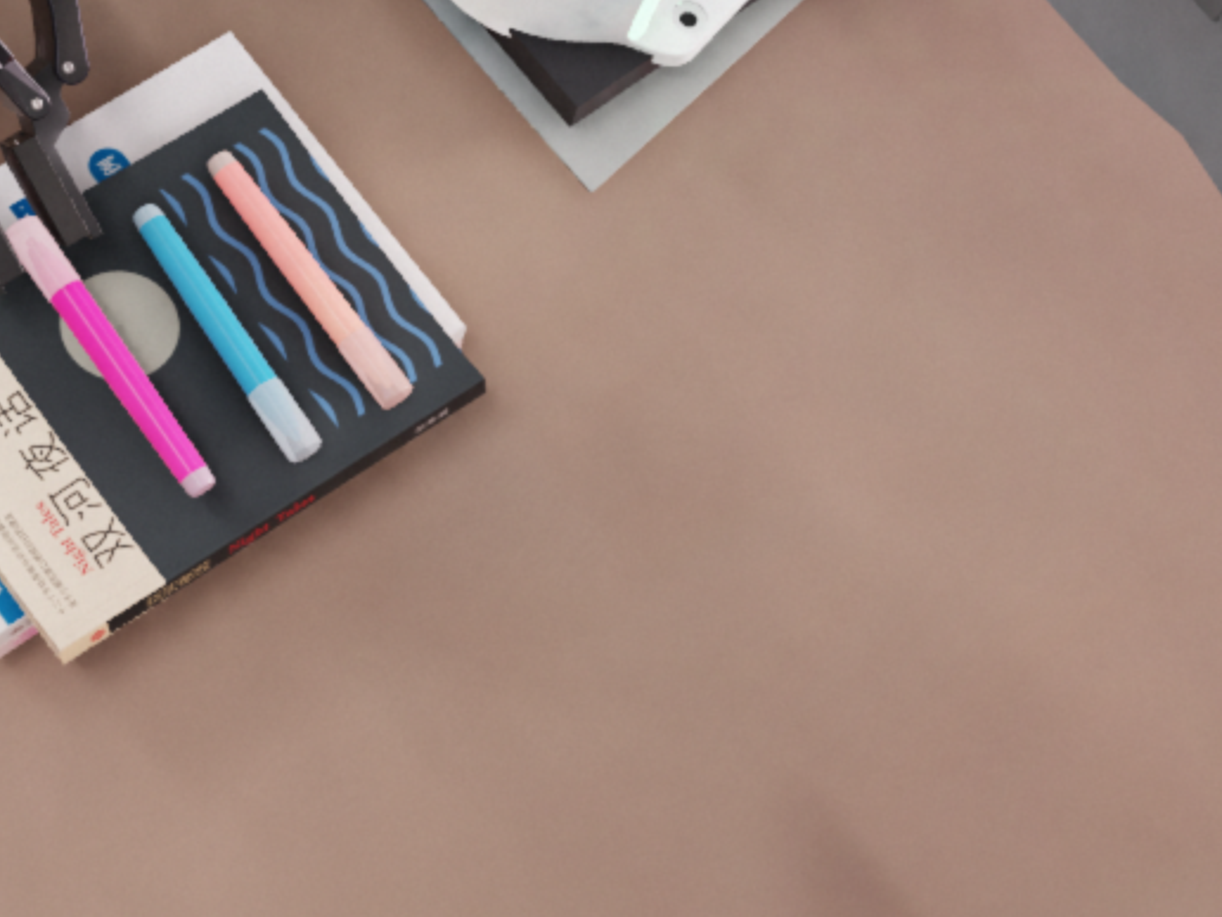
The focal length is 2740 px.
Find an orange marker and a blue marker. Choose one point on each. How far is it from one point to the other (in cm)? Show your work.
Orange marker: pixel (299, 264), depth ≈ 114.8 cm
Blue marker: pixel (200, 292), depth ≈ 113.4 cm
Offset in the image plane ≈ 4.1 cm
Depth offset = 114.8 − 113.4 = 1.4 cm
Total distance = √(offset in the image plane² + depth offset²) = √(4.1² + 1.4²) = 4.3 cm
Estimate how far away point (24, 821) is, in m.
1.102
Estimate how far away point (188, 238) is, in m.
1.156
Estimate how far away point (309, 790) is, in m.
1.131
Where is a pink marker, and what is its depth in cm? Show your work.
Position in the image: (114, 349)
Opposite edges: (62, 286), (205, 492)
Apparent size = √((205 − 62)² + (492 − 286)²) = 251 px
Actual size ≈ 10.0 cm
Distance = focal length × actual size ÷ apparent size = 2740 × 10.0 ÷ 251 = 109.2 cm
